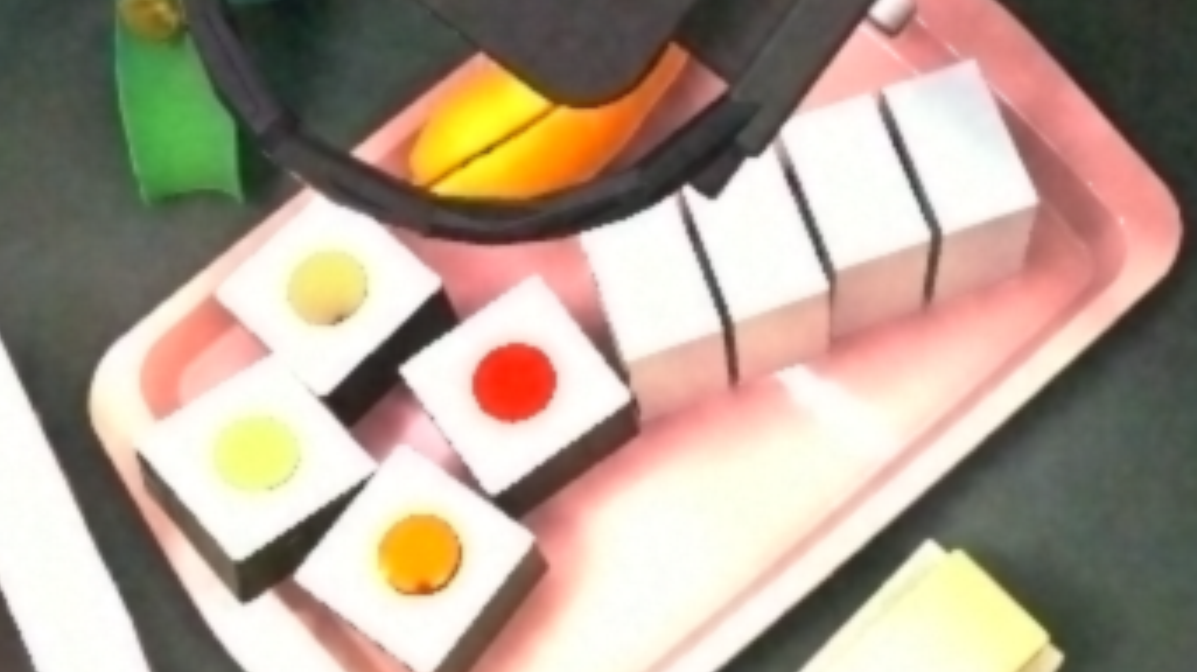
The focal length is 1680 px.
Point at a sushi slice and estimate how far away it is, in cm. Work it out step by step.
Position in the image: (292, 470)
Opposite edges: (182, 532), (326, 409)
Apparent span = √((326 - 182)² + (532 - 409)²) = 189 px
Physical span ≈ 4.0 cm
Depth = focal length × physical span / apparent span = 1680 × 4.0 / 189 = 35.6 cm
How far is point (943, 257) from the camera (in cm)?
35.5
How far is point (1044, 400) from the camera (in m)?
0.373
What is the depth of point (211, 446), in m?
0.356
